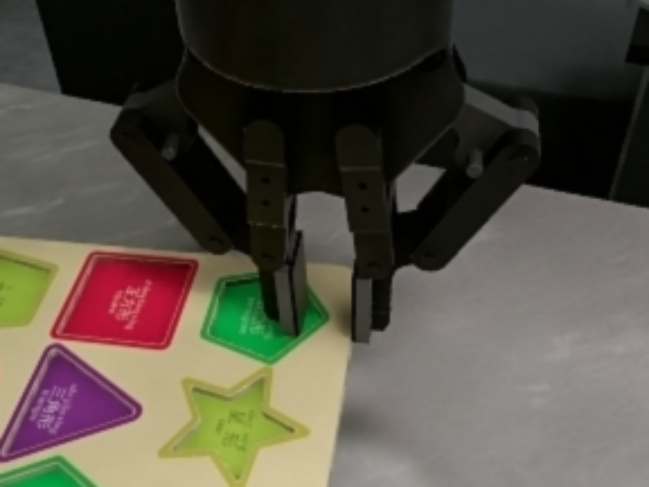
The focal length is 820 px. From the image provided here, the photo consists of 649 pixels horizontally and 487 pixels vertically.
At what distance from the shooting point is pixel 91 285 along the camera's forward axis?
1.105 ft

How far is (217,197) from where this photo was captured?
0.288 metres

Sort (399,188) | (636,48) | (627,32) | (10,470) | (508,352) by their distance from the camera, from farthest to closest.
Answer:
(627,32), (636,48), (399,188), (508,352), (10,470)

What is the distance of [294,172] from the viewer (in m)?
0.254

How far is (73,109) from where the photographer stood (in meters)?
0.477

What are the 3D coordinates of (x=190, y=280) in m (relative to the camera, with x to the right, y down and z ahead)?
(-0.055, 0.015, 0.332)

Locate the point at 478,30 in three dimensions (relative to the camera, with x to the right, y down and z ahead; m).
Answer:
(0.136, -0.188, 0.742)

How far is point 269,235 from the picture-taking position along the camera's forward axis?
273 mm

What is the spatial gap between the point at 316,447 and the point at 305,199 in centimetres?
16.5

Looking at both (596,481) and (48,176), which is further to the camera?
(48,176)

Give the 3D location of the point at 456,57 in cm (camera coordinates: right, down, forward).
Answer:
(3.7, -5.3, 23.7)

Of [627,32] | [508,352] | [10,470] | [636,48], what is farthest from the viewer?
[627,32]

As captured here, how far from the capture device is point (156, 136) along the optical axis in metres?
0.256

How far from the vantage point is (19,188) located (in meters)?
0.424

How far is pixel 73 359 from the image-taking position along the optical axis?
0.304 m

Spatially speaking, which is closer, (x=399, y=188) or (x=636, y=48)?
(x=399, y=188)

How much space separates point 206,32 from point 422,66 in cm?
6.0

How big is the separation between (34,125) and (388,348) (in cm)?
25.5

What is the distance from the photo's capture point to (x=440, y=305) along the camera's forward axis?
0.359m

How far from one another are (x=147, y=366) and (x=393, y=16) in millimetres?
167

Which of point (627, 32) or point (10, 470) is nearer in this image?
point (10, 470)

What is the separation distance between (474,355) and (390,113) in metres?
0.139

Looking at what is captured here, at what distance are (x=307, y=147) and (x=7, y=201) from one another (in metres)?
0.232
